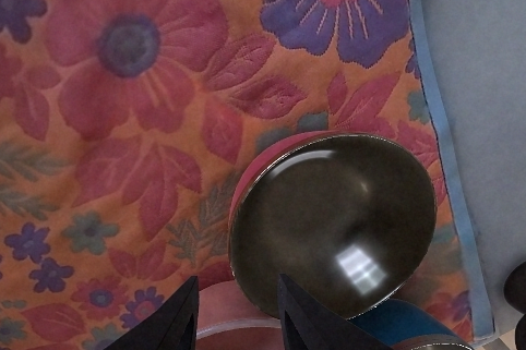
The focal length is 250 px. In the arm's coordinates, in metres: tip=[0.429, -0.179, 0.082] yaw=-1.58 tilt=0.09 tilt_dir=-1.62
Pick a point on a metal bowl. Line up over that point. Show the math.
Metal bowl: at (295, 213)
Where the gripper would land: (230, 240)
Offset right in the picture ≈ 0.051 m
Offset up in the picture ≈ -0.006 m (measured parallel to the ground, though from here the point appears above the landing spot)
Picture right, in the arm's axes = (cos(yaw), sin(yaw)) = (cos(-1.58), sin(-1.58)) = (-0.009, -1.000)
Picture up, in the arm's axes = (-sin(yaw), cos(yaw)) = (1.000, -0.009)
Move = offset right × picture right + offset up × picture up = 0.051 × (-0.009, -1.000) + (-0.006) × (1.000, -0.009) = (-0.006, -0.051) m
New position = tip + move = (0.429, -0.179) + (-0.006, -0.051) = (0.423, -0.230) m
Length of the move = √((-0.006)² + (-0.051)²) = 0.051 m
Already lined up (within 0.02 m)? 0.051 ≥ 0.02, so no
